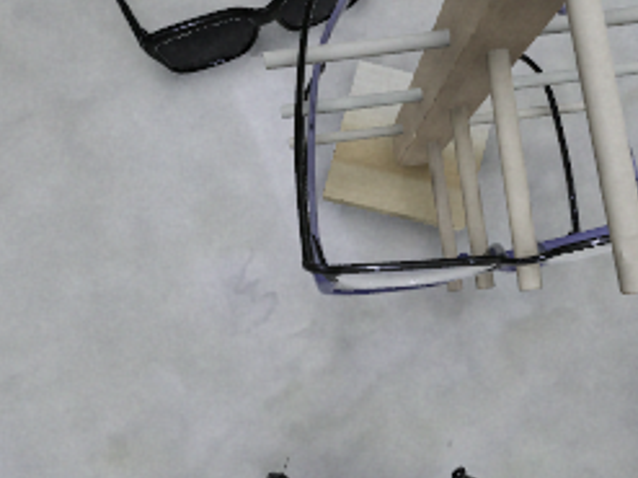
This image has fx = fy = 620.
Between the surface at (140, 176) and the black framed clear glasses near (430, 267), the one that lies farther from the camera is the surface at (140, 176).
The camera sees the black sunglasses near (226, 40) at a depth of 39.1 centimetres.
The depth of the surface at (184, 187) is 40.9 centimetres.
In the real scene, the black sunglasses near (226, 40) and the surface at (184, 187) are separated by 9.5 centimetres, point to point.
Relative to the camera, the surface at (42, 432) sits at a depth of 39.5 centimetres.
In terms of distance to the camera, between the surface at (133, 412) and the surface at (504, 47) the larger belongs to the surface at (133, 412).
